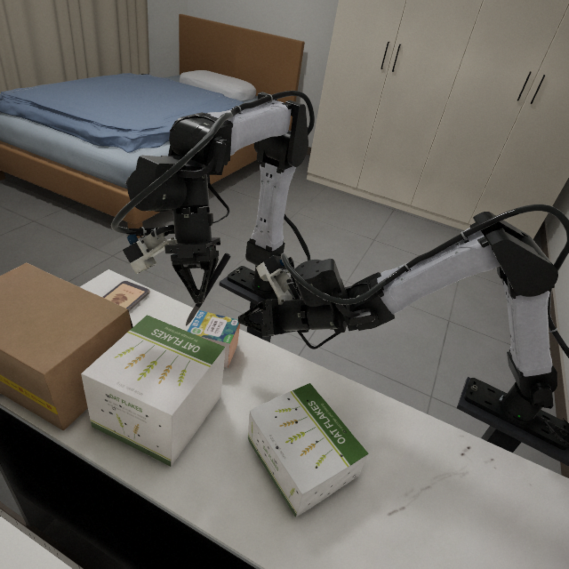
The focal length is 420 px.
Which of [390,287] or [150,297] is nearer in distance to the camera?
[390,287]

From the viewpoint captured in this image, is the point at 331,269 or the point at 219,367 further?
the point at 219,367

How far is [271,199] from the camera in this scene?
0.878m

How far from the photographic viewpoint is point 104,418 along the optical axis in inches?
27.07

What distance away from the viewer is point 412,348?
2045 millimetres

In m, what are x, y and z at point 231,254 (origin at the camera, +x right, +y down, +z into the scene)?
(-0.315, -0.177, 2.482)

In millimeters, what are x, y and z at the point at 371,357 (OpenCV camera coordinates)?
(407, 344, 1954)

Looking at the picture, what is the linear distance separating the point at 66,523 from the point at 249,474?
1.834ft

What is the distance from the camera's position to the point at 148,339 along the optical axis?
0.722 metres

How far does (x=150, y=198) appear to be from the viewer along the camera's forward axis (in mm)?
566

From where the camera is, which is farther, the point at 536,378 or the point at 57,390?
the point at 536,378

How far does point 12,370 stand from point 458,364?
185.9cm

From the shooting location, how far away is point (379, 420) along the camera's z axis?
0.820 meters

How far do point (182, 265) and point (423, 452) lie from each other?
1.819 ft

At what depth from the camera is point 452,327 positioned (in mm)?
2226

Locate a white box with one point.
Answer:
(296,428)

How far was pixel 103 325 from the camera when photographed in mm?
718

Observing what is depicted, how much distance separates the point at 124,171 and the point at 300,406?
194.1 cm
